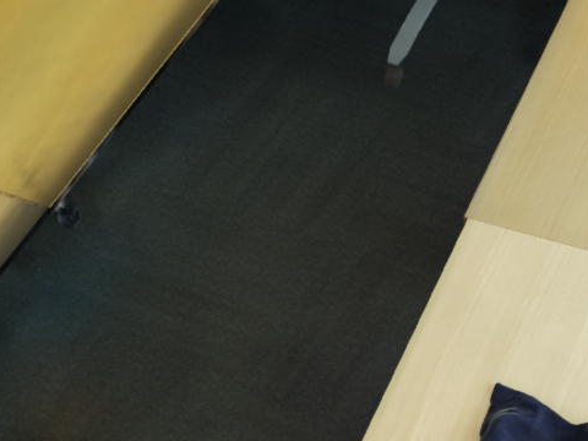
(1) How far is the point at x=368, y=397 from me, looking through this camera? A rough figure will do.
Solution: 5.5 metres
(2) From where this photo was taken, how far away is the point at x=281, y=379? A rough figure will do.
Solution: 5.6 metres
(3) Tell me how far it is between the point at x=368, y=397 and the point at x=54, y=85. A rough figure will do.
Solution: 1.2 metres
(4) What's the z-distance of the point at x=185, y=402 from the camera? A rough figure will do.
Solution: 5.5 metres
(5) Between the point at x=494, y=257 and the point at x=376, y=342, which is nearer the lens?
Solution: the point at x=494, y=257
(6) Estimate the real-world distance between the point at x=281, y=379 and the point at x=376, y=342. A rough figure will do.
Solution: 0.3 metres
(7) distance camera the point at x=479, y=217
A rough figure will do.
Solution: 5.0 metres
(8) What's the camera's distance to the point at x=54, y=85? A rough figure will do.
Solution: 5.4 metres
